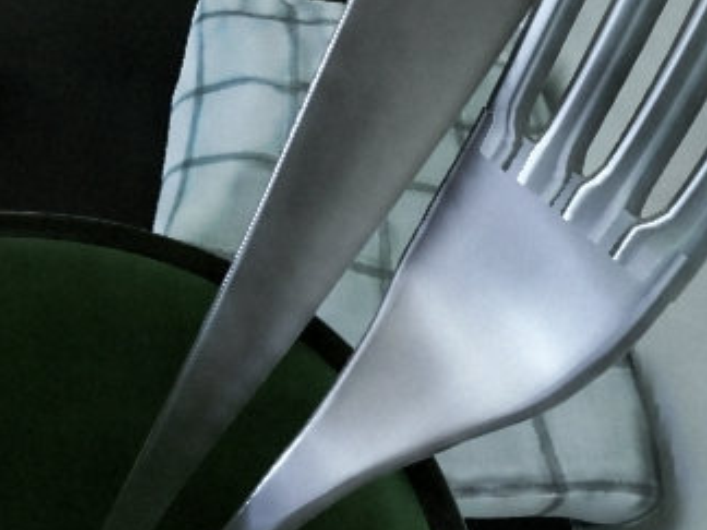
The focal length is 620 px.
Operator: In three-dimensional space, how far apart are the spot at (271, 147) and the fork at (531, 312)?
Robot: ~182 mm
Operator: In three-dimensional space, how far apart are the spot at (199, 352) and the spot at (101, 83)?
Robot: ~232 mm
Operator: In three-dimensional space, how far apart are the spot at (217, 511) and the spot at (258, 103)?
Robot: ~155 mm
